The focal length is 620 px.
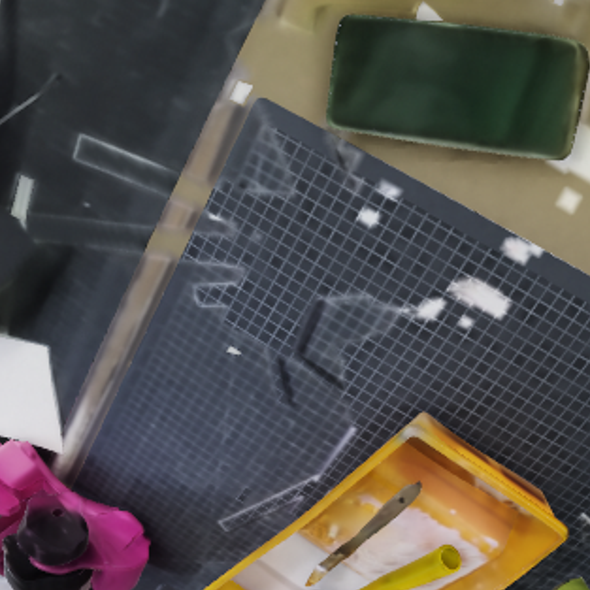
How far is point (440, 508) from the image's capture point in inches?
18.15

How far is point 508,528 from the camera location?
465 mm

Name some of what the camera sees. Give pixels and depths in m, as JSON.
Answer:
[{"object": "dark smartphone", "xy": [442, 89], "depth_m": 0.367}]

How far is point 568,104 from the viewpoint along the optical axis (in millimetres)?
349

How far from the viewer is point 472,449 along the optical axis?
1.487 feet

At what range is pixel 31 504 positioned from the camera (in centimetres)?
54.7

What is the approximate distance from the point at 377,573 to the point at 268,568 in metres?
0.107

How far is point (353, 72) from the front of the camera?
378 millimetres

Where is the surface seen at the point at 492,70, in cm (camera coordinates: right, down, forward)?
(12.5, -13.3, 35.4)

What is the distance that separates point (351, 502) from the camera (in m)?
0.477

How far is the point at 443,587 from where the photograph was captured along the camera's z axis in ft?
1.608

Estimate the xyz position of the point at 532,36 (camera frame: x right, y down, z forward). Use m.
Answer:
(0.149, -0.150, 0.339)
